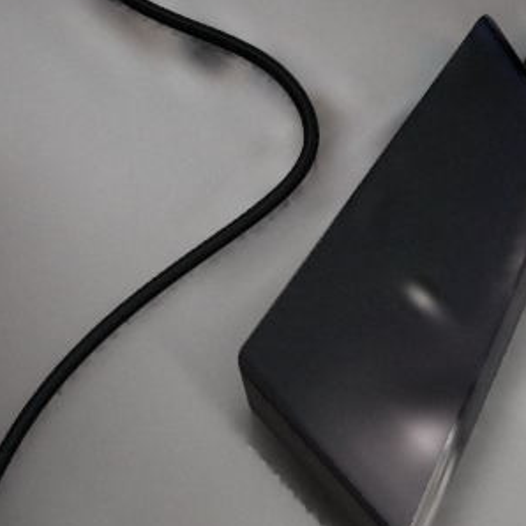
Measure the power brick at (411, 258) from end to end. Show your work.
True span ~ 12.0 cm
Opposite edges: (317, 483), (505, 37)
Apparent span = sqrt((505 - 317)**2 + (483 - 37)**2) = 484 px
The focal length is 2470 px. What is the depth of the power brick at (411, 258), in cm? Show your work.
Depth = focal length * true span / apparent span = 2470 * 12.0 / 484 = 61.2 cm
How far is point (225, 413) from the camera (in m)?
0.602
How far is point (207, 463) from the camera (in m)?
0.597
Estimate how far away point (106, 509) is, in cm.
59.2
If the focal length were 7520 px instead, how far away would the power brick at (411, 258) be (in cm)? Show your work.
Depth = focal length * true span / apparent span = 7520 * 12.0 / 484 = 186.4 cm
